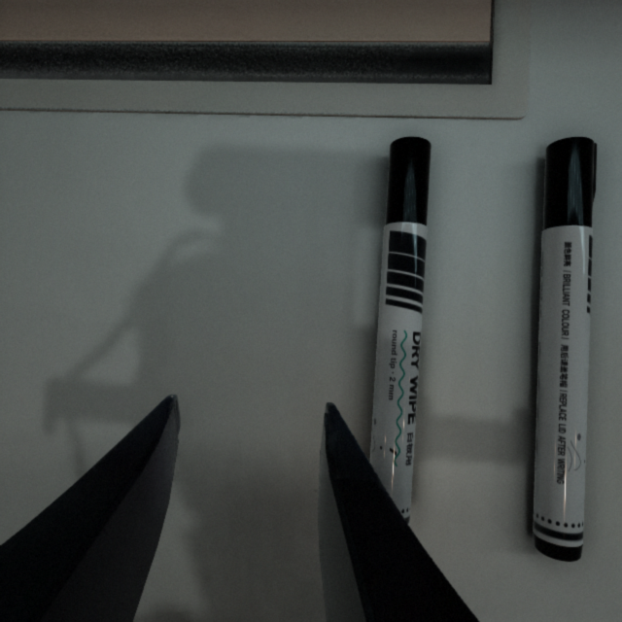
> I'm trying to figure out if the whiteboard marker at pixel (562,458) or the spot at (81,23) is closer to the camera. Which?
whiteboard marker at pixel (562,458)
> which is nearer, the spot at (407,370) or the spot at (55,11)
spot at (407,370)
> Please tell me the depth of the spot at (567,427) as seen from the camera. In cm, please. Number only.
14.6
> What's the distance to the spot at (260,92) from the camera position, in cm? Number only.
17.7
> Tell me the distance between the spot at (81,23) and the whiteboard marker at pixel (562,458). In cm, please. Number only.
25.1
